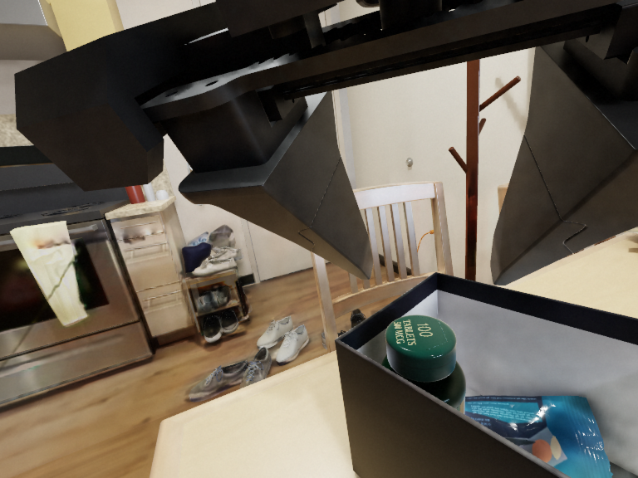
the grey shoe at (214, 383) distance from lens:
130.7 cm.
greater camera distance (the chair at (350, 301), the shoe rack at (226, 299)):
The shoe rack.
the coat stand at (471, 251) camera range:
110.7 cm.
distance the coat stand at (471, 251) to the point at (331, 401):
106.7 cm.
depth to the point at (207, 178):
7.4 cm.
